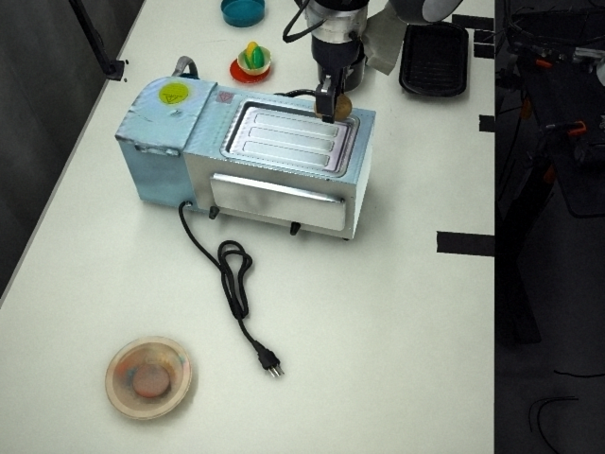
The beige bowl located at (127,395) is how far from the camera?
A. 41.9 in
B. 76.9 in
A. 41.9 in

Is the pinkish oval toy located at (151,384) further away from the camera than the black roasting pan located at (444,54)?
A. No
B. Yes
A. No

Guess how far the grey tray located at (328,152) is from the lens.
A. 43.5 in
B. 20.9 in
A. 43.5 in

